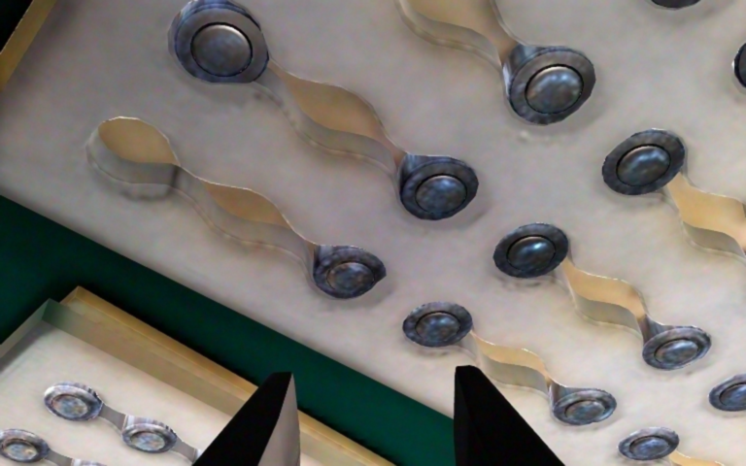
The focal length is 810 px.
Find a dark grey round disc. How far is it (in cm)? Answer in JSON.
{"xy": [540, 85], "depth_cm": 10.9}
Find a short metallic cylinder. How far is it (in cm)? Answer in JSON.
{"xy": [530, 258], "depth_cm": 13.0}
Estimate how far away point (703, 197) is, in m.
0.131
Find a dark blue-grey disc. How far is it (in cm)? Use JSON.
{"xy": [235, 49], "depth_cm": 10.4}
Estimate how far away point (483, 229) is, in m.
0.126
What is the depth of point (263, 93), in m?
0.109
